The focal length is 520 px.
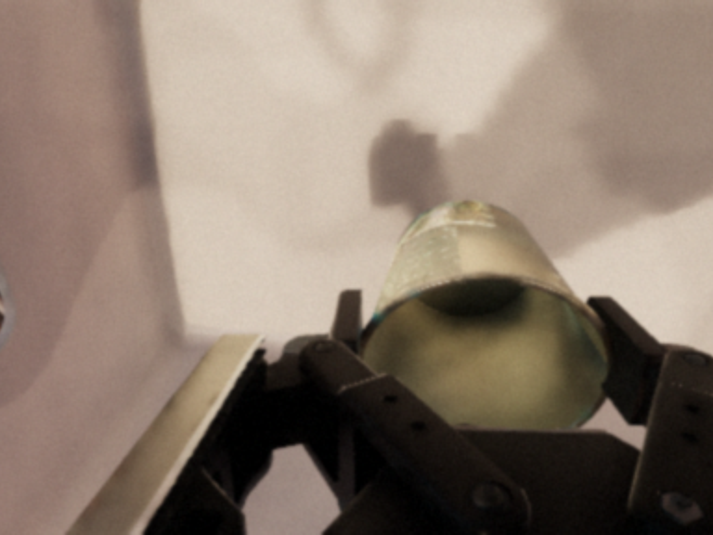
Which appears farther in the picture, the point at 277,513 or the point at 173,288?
the point at 173,288

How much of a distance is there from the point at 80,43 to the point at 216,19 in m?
0.05

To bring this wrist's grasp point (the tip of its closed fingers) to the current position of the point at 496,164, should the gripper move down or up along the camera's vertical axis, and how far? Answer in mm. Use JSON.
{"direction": "up", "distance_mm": 62}

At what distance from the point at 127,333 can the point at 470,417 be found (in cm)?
17.5

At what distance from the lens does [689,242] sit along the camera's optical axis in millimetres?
258

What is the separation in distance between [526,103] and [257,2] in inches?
4.77

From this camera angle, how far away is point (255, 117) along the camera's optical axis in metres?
0.24

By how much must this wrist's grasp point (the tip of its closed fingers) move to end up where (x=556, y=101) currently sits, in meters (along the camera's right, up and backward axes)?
(0.050, 0.086, -0.053)

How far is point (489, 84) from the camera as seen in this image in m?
0.22

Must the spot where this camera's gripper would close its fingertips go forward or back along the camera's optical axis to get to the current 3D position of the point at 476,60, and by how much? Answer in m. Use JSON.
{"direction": "forward", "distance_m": 0.046}

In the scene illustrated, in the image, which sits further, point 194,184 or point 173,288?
point 173,288

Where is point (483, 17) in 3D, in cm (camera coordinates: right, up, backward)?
(5.1, 10.1, -20.8)

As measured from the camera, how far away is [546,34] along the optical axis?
21.0cm

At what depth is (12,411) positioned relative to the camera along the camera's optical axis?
18.7cm

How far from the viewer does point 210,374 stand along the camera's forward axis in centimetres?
10.2

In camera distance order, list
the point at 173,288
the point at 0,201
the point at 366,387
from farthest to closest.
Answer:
the point at 173,288
the point at 0,201
the point at 366,387

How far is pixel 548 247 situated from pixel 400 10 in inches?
5.37

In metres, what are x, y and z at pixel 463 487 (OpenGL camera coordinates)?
(0.015, -0.031, -0.073)

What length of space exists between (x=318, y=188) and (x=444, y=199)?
0.205 feet

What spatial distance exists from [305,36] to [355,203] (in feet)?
0.26

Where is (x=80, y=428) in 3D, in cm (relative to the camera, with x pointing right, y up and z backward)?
(-12.2, -7.1, -23.0)

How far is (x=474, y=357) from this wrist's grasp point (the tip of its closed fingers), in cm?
3.4

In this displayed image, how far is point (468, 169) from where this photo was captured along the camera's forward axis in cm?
24.4

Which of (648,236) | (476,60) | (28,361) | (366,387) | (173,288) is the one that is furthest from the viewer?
(173,288)

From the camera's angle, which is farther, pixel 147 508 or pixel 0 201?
pixel 0 201

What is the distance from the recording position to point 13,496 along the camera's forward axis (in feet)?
0.64

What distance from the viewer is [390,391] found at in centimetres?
9.6
